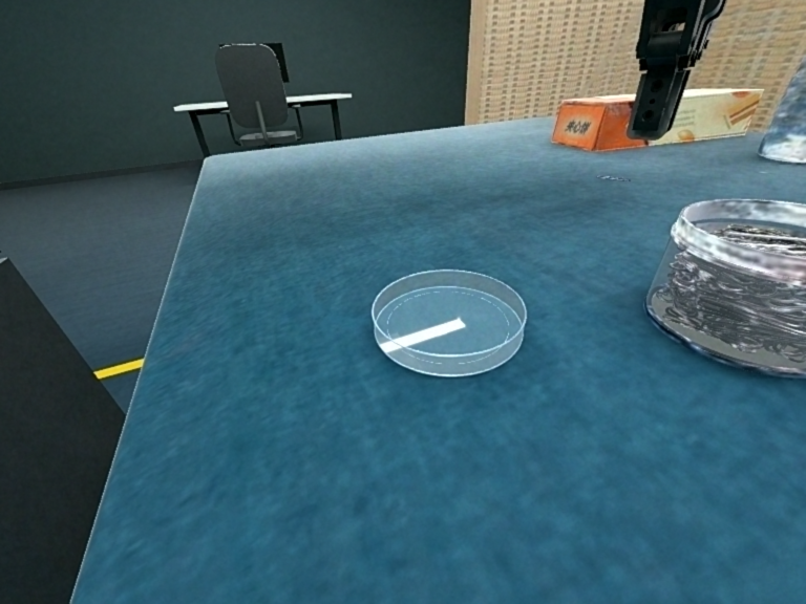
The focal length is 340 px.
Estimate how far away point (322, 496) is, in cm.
8.6
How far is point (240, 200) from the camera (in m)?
0.321
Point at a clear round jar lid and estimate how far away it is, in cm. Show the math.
Position in the image: (423, 315)
Opposite edges: (373, 322), (524, 322)
Size in the image = 524 - 373 = 151 px
Physical size ≈ 6.1 cm
Distance = focal length × physical size / size in the image = 340 × 6.1 / 151 = 13.7 cm
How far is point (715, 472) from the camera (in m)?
0.085
